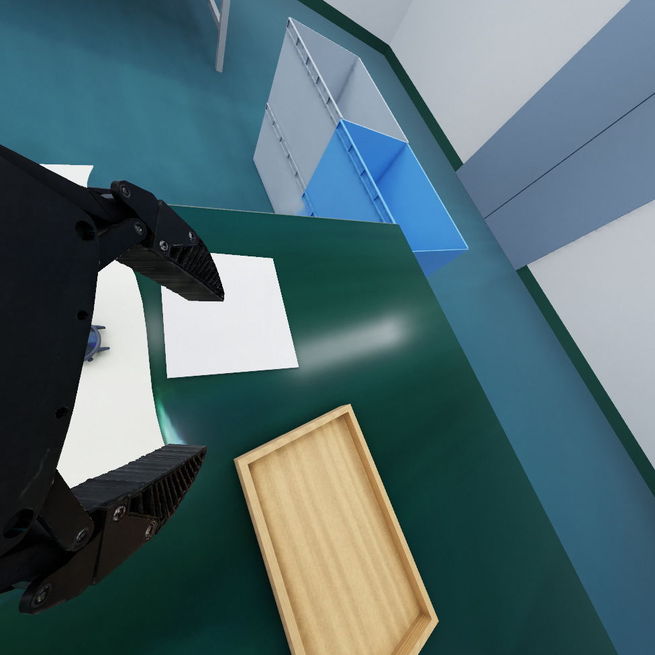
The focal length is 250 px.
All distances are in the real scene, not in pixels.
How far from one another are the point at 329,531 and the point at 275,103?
1.74m

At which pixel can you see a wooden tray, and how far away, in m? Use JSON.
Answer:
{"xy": [400, 543], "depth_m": 0.309}

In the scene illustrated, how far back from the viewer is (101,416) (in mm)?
232

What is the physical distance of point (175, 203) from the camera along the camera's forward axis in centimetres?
120.4

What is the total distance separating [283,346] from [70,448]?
0.23 m

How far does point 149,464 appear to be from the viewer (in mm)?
124

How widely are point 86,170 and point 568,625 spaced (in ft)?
3.34

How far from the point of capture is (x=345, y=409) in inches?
13.41

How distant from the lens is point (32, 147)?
98.5cm

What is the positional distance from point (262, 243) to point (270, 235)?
25mm

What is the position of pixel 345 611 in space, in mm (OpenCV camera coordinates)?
(19, 310, 265)

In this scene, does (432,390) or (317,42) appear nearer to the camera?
(432,390)

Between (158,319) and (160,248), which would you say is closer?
(160,248)

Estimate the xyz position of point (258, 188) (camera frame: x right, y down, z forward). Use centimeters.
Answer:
(-43.0, -86.0, 152.2)

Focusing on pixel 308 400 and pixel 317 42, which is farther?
pixel 317 42

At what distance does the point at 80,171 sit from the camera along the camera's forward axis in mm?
310

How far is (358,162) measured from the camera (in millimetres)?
919

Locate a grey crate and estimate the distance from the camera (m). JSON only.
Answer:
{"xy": [331, 78], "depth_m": 1.353}

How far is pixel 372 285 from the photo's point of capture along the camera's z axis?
508 mm
